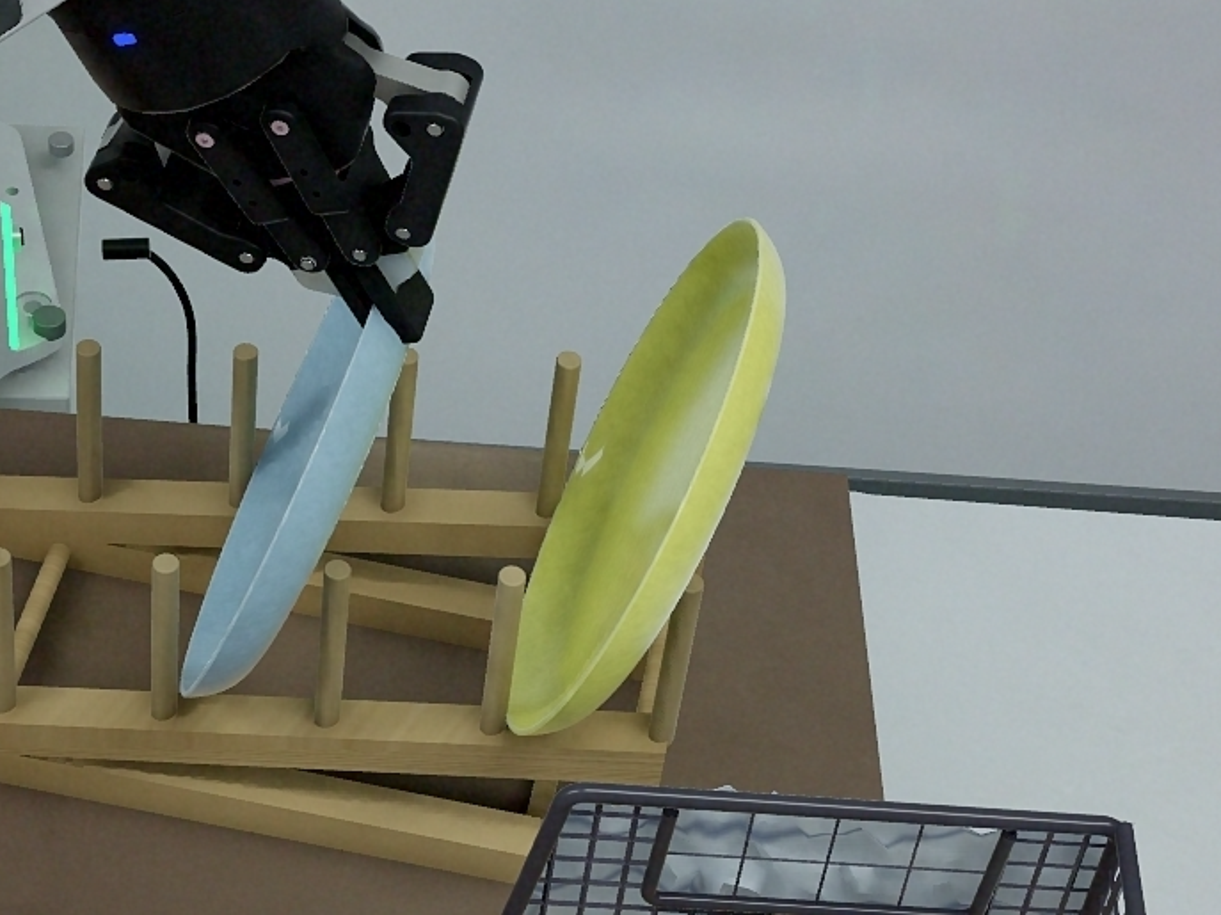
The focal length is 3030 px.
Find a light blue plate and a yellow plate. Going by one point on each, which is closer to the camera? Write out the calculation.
Light blue plate: pixel (333, 445), depth: about 92.1 cm
Yellow plate: pixel (713, 372), depth: about 101.3 cm
Compare the depths: 92.1 < 101.3
Closer to the camera: light blue plate
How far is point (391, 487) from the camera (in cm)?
108.6
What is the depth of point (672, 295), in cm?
106.3
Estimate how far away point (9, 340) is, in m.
1.338
